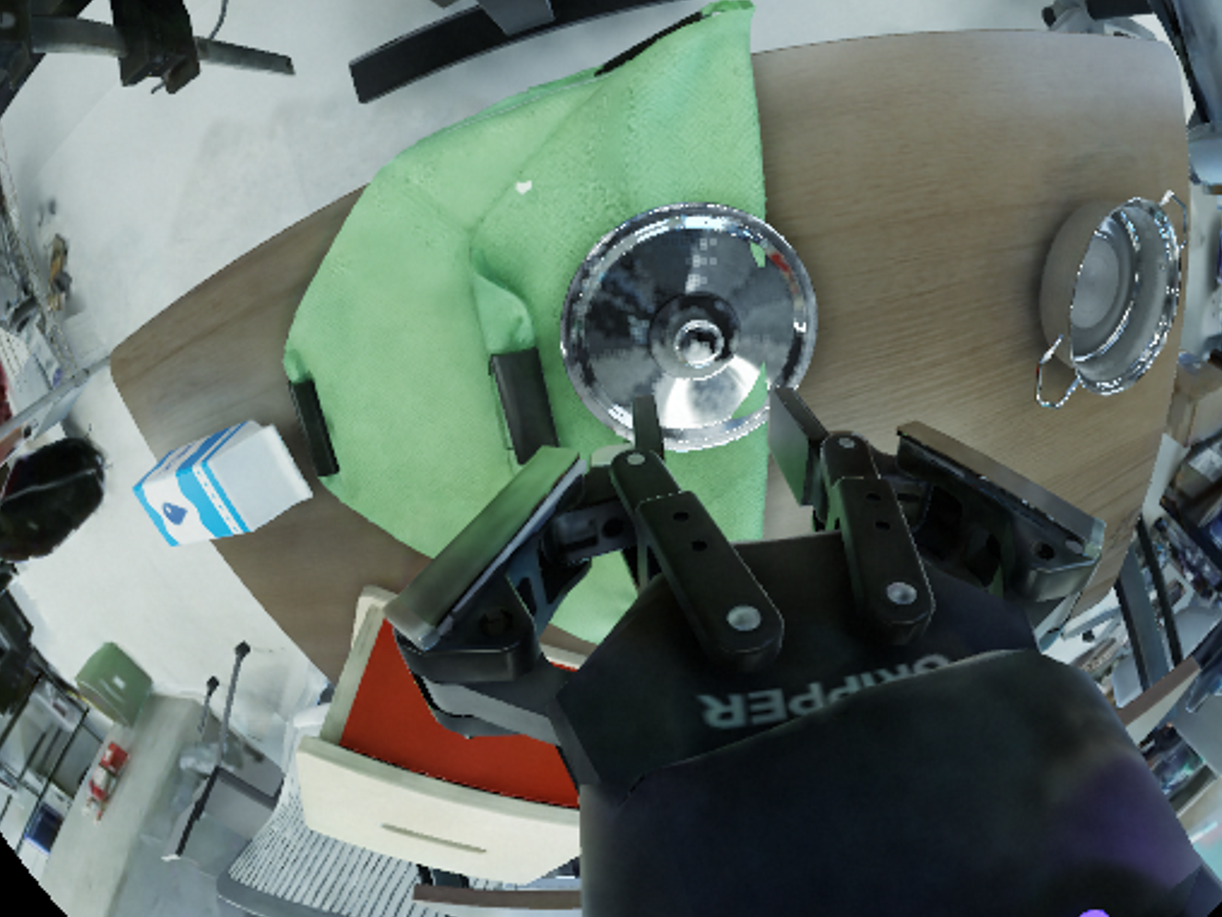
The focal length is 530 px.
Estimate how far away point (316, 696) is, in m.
0.736
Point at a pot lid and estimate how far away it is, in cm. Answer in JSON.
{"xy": [698, 323], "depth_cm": 18.3}
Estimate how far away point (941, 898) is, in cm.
2.0
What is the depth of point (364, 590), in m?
0.251
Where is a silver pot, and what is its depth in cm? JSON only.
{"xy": [1122, 253], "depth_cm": 19.2}
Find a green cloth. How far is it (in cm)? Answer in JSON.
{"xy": [532, 188], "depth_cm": 17.4}
